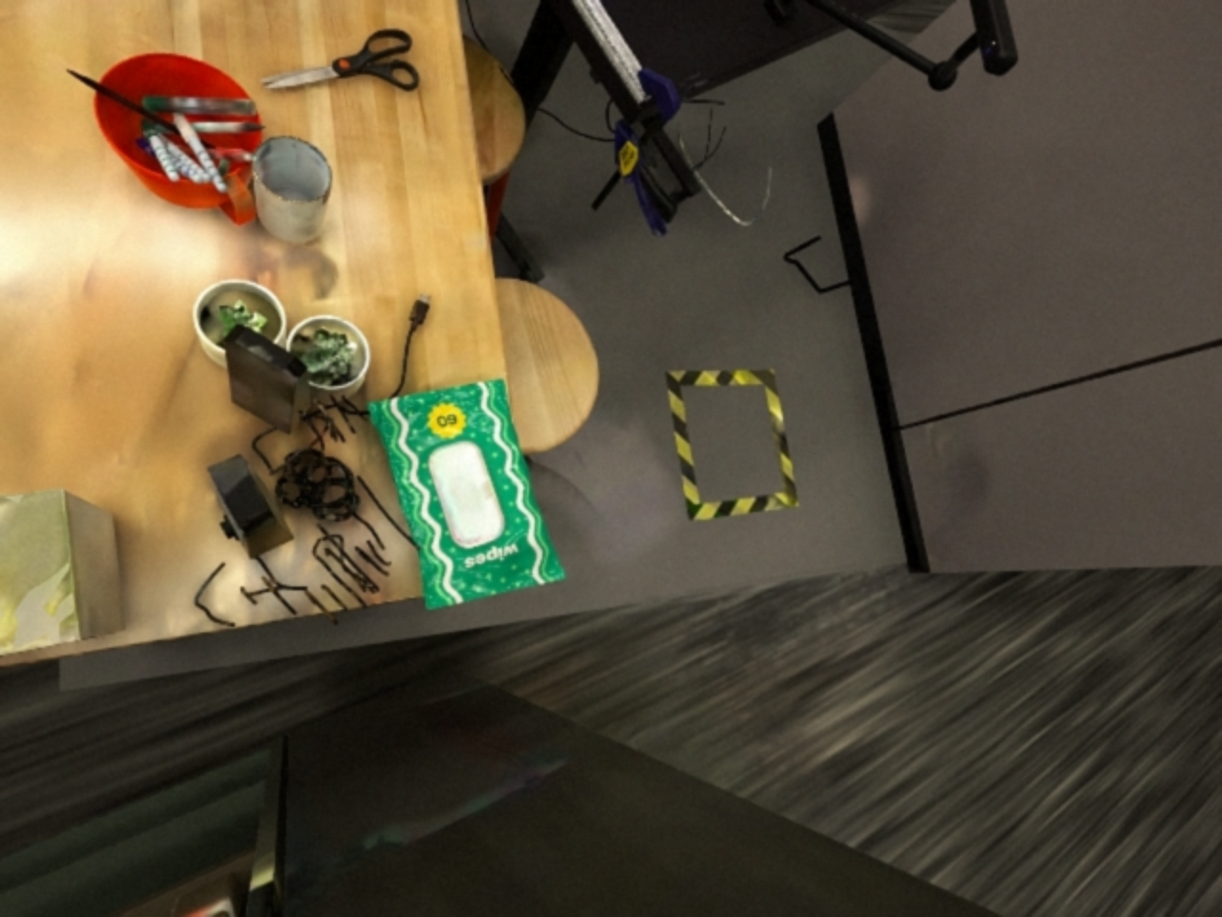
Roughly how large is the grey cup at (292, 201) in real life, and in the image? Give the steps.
Actual size ≈ 10.9 cm
Edges: (292, 136), (292, 242)
Size in the image = 242 - 136 = 106 px
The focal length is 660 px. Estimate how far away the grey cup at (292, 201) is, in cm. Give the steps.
Distance = focal length × actual size / size in the image = 660 × 10.9 / 106 = 67.9 cm
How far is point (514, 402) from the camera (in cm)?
116.8
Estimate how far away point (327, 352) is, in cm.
68.7
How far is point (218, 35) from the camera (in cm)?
75.6
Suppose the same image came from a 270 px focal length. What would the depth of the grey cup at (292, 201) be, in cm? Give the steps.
Distance = focal length × actual size / size in the image = 270 × 10.9 / 106 = 27.8 cm
